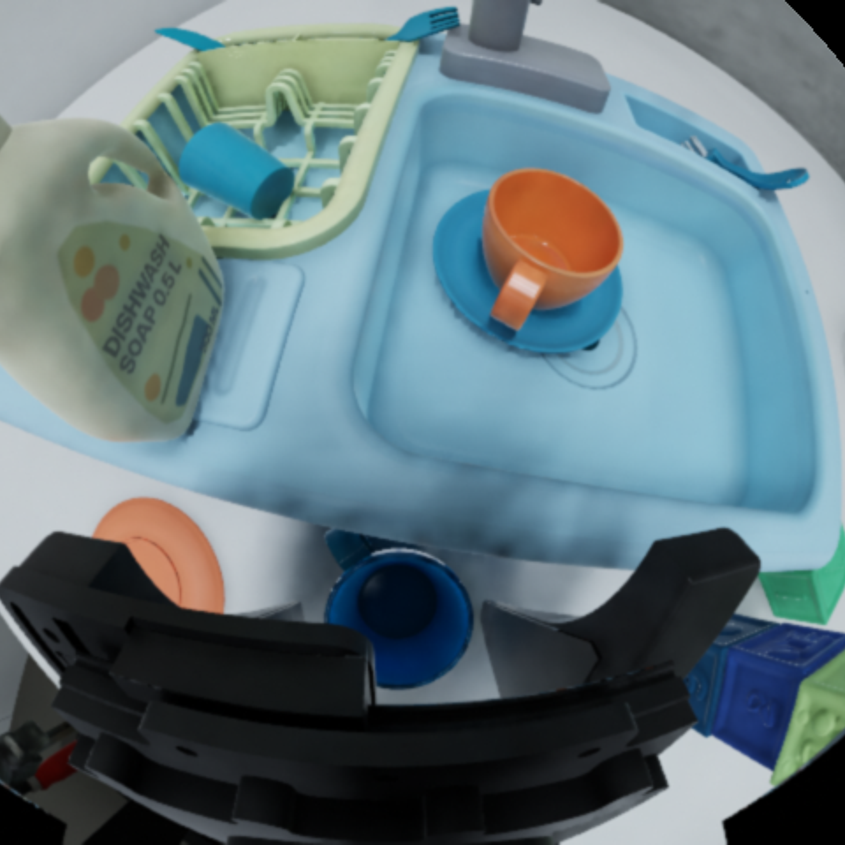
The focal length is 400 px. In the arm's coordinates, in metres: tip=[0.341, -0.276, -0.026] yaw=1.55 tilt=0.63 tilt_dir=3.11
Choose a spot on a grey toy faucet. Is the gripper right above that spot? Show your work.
Grey toy faucet: pixel (481, 51)
Where the gripper would land: (391, 596)
Offset right in the image: about 0.043 m
Offset up in the image: about 0.234 m
Image right, in the arm's axes = (cos(yaw), sin(yaw)) = (cos(1.55), sin(1.55)) = (0.021, 1.000)
Image up, in the arm's axes = (-sin(yaw), cos(yaw)) = (-1.000, 0.021)
Move = offset right * image right + offset up * image up = 0.043 * (0.021, 1.000) + 0.234 * (-1.000, 0.021) = (-0.233, 0.048) m
Target = tip + move = (0.341, -0.276) + (-0.233, 0.048) = (0.108, -0.228) m
Length of the move = sqrt((-0.233)^2 + 0.048^2) = 0.238 m
Lined up (within 0.02 m)? 0.238 >= 0.02, so no
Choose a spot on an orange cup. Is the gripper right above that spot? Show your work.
Orange cup: pixel (532, 227)
Where the gripper would land: (391, 596)
Offset right in the image: about 0.070 m
Offset up in the image: about 0.173 m
Image right, in the arm's axes = (cos(yaw), sin(yaw)) = (cos(1.55), sin(1.55)) = (0.021, 1.000)
Image up, in the arm's axes = (-sin(yaw), cos(yaw)) = (-1.000, 0.021)
Move = offset right * image right + offset up * image up = 0.070 * (0.021, 1.000) + 0.173 * (-1.000, 0.021) = (-0.172, 0.074) m
Target = tip + move = (0.341, -0.276) + (-0.172, 0.074) = (0.169, -0.202) m
Length of the move = sqrt((-0.172)^2 + 0.074^2) = 0.187 m
Lined up (within 0.02 m)? 0.187 >= 0.02, so no
